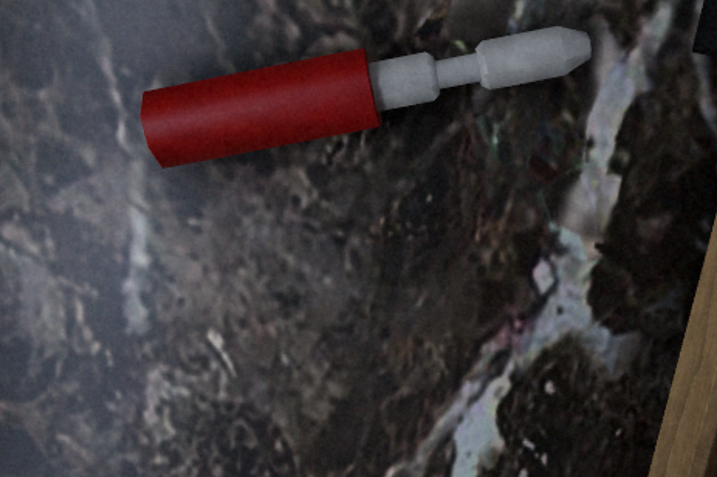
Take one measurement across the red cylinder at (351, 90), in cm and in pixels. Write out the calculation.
Actual span ≈ 7.4 cm
Endpoints: (144, 131), (591, 44)
Span in pixels = √((591 − 144)² + (131 − 44)²) = 455 px
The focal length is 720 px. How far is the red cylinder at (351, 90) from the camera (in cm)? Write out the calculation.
Depth = focal length × actual span / span in pixels = 720 × 7.4 / 455 = 11.7 cm
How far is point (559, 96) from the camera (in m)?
0.128
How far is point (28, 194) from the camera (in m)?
0.133
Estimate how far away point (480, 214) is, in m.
0.132
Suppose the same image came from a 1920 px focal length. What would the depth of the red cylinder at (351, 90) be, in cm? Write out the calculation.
Depth = focal length × actual span / span in pixels = 1920 × 7.4 / 455 = 31.2 cm
